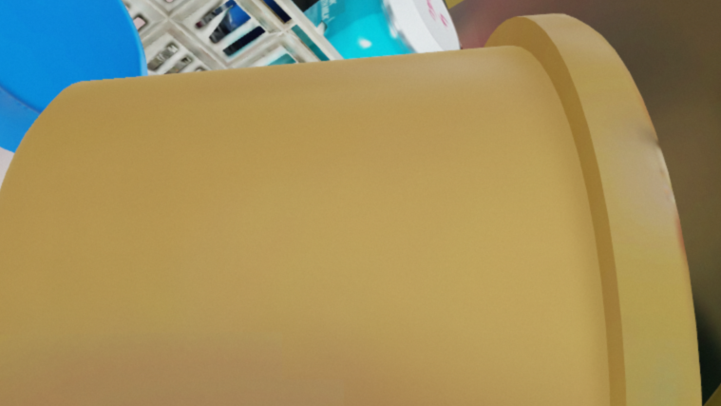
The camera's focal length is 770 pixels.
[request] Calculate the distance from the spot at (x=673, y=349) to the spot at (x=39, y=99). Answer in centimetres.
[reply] Best guess: 18.4 centimetres.
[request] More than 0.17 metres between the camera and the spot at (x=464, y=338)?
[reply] nope
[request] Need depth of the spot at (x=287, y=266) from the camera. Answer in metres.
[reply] The spot at (x=287, y=266) sits about 0.088 metres away.
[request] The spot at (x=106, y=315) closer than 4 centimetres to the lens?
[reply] nope
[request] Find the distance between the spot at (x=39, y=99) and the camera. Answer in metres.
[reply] Somewhere near 0.211 metres.
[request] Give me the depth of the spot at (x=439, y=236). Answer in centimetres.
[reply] The camera is 8.9 centimetres from the spot at (x=439, y=236).
